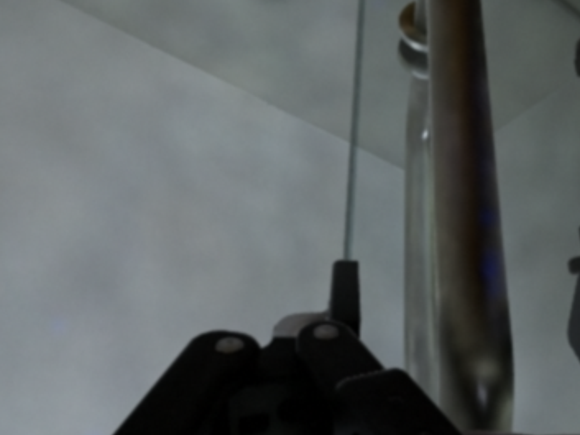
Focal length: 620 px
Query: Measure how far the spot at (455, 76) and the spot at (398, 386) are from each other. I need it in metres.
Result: 0.118 metres
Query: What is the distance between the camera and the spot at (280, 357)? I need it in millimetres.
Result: 123 millimetres
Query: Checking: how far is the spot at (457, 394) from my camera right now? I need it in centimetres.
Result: 14.0 centimetres
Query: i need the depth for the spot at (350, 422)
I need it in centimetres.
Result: 9.6 centimetres
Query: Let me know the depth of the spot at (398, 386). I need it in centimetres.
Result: 9.6 centimetres
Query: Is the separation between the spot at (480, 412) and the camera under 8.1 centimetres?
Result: no
